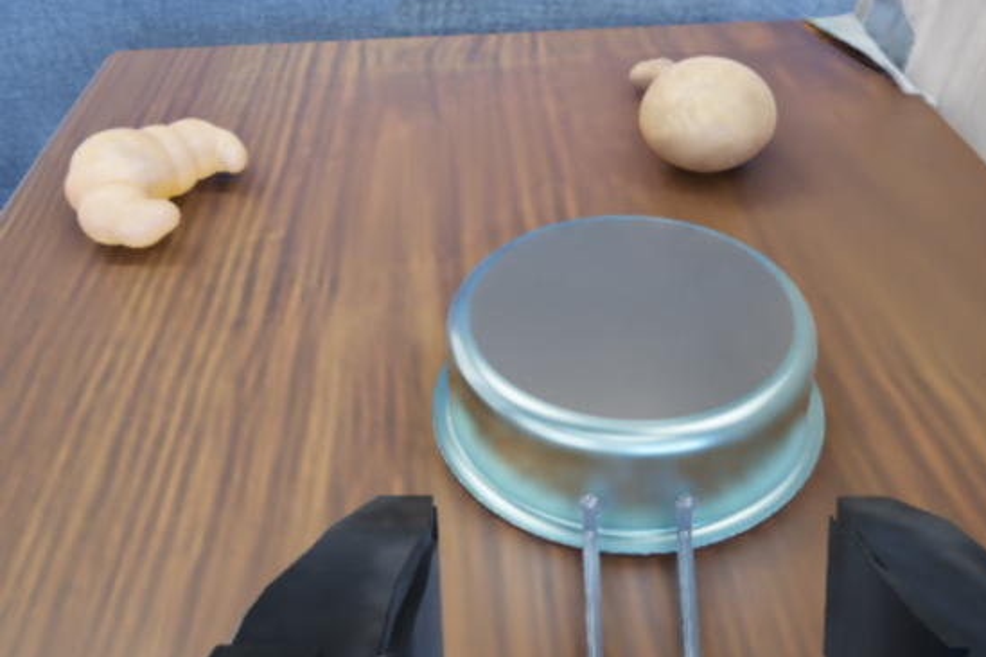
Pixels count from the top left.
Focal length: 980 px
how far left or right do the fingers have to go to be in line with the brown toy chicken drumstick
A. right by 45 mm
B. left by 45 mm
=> A
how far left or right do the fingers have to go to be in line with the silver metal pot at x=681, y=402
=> Right by 14 mm
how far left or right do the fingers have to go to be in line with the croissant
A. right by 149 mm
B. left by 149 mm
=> B
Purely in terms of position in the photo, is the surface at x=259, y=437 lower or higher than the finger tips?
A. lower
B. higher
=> B
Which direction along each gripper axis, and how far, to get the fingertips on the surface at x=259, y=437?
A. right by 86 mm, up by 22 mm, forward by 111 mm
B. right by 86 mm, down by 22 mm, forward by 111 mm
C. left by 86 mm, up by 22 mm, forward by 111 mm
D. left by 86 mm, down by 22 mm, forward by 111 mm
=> D
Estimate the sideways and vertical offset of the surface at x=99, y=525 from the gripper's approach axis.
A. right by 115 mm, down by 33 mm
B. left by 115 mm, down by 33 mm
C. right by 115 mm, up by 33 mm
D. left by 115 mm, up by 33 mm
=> B
